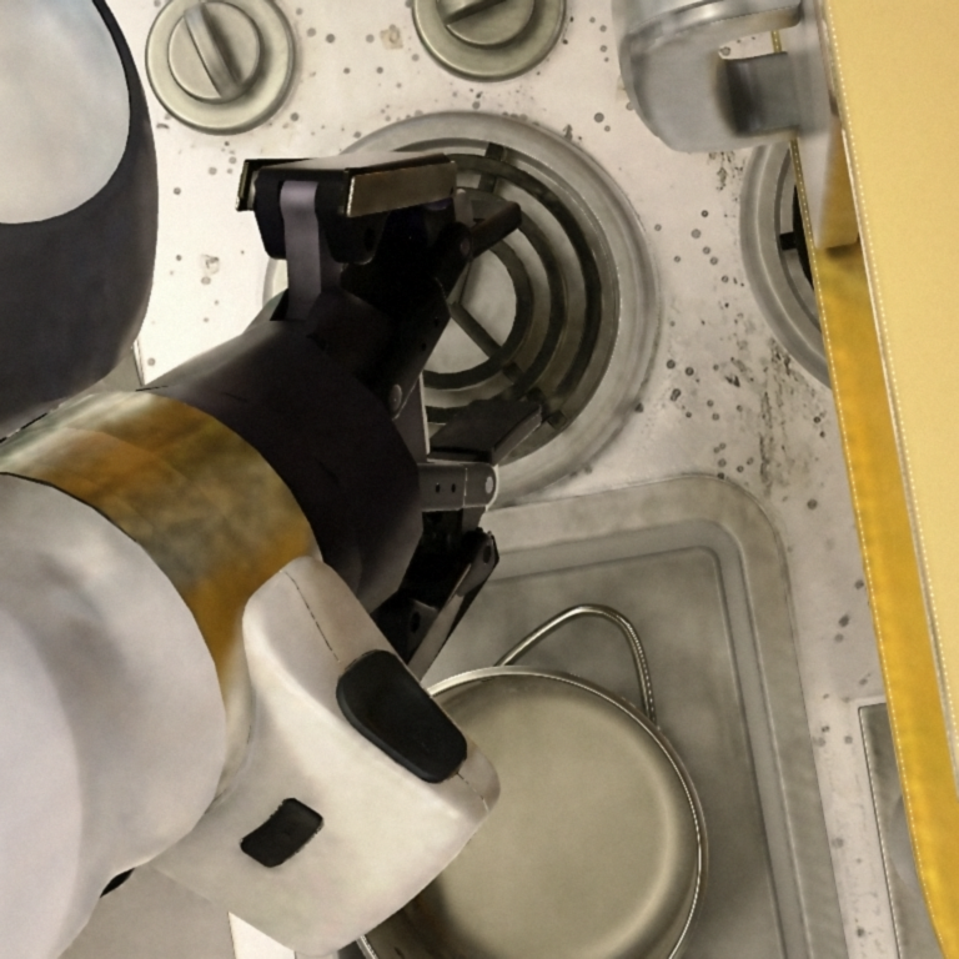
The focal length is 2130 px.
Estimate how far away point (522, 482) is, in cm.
71.6
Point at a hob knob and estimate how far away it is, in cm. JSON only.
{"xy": [209, 59], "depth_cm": 72.4}
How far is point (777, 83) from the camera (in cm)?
44.1
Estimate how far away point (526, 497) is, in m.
0.726
